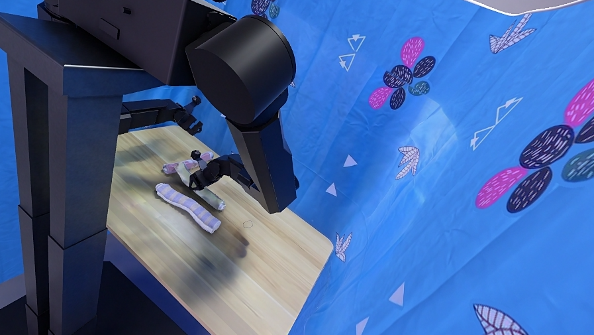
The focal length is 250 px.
Need to know how much deeper the point at column 122, row 279 is than the point at column 102, row 119. Use mm.

704 mm.

Using depth, how far is the green patterned rolled towel @ column 207, row 194 from the point at column 288, row 173 (mm)?

510 mm.

quick check: the green patterned rolled towel @ column 207, row 194 or the point at column 185, row 254 closer to cam?

The point at column 185, row 254.

how much further is the point at column 199, row 261 than the point at column 277, row 130 from the cam
Use mm.

321 mm.

